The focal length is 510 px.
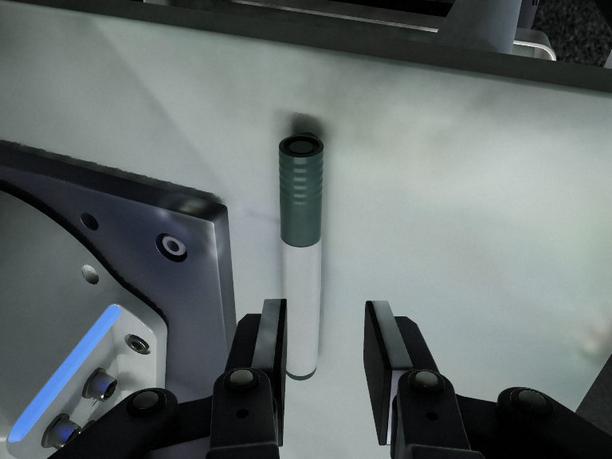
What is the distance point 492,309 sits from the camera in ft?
0.703

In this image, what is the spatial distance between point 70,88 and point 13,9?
0.120ft

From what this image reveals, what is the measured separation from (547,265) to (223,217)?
0.449 ft

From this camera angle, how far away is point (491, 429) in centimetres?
10.2

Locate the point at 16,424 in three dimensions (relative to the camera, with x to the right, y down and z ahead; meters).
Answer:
(-0.127, 0.086, 0.224)

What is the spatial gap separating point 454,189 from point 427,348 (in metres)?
0.077

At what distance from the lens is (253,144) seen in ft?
0.688

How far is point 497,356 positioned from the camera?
0.751ft

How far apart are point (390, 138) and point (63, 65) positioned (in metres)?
0.146

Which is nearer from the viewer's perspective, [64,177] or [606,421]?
[64,177]

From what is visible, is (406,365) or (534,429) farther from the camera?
(406,365)

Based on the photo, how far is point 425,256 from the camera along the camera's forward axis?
211 millimetres

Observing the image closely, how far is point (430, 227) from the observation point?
20.2cm

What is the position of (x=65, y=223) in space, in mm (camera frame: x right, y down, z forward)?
(-125, -3, 266)

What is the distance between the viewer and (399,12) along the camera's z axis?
27.35 inches

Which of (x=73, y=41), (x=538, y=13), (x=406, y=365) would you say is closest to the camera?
(x=406, y=365)

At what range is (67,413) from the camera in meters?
0.268

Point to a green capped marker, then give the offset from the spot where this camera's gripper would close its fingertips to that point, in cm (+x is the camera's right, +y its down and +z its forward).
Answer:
(304,322), offset (-0.7, 1.3, 8.2)
